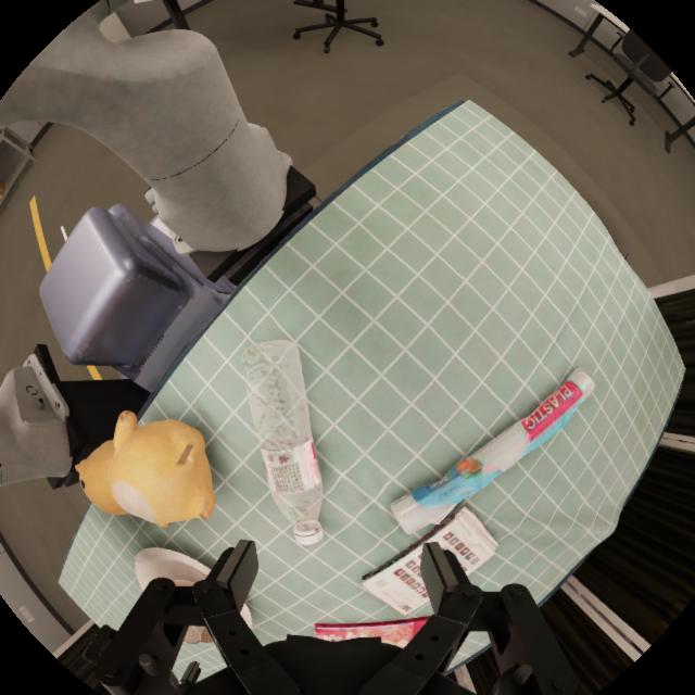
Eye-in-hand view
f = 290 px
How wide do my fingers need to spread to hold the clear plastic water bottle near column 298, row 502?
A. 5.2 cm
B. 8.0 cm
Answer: A. 5.2 cm
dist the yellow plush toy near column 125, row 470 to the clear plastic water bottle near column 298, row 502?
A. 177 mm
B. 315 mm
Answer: A. 177 mm
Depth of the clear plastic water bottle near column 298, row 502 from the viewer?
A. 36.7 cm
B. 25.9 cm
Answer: B. 25.9 cm
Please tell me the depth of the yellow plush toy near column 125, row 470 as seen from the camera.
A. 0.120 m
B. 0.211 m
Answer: B. 0.211 m
